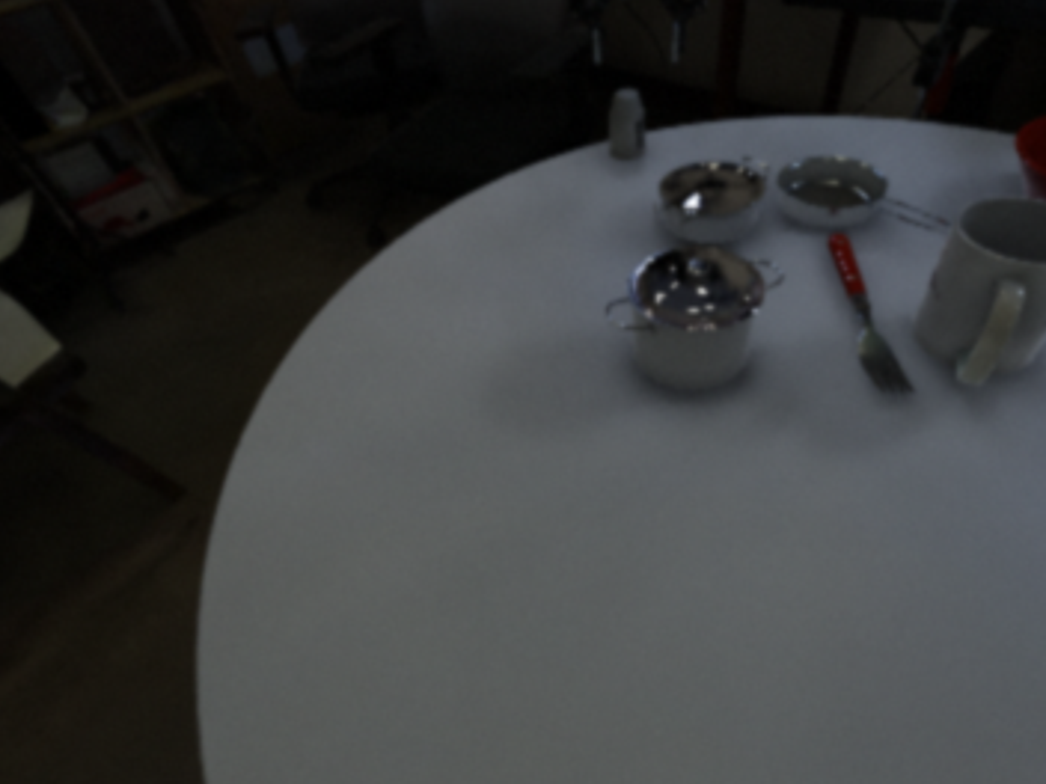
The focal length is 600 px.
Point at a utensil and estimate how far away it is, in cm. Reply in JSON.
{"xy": [878, 357], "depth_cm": 45.3}
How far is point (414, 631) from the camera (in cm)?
35.4
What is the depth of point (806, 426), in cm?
42.0
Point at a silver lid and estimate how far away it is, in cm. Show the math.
Pixel: (661, 286)
Opposite edges: (629, 288), (763, 288)
Apparent span = 763 − 629 = 134 px
Real span ≈ 9.3 cm
Distance = focal length × real span ÷ apparent span = 600 × 9.3 ÷ 134 = 41.6 cm
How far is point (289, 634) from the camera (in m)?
0.363
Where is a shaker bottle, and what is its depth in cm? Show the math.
Pixel: (631, 117)
Opposite edges: (628, 89), (628, 159)
Apparent span = 159 − 89 = 70 px
Real span ≈ 7.7 cm
Distance = focal length × real span ÷ apparent span = 600 × 7.7 ÷ 70 = 66.0 cm
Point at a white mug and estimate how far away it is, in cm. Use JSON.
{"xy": [1002, 247], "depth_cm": 43.9}
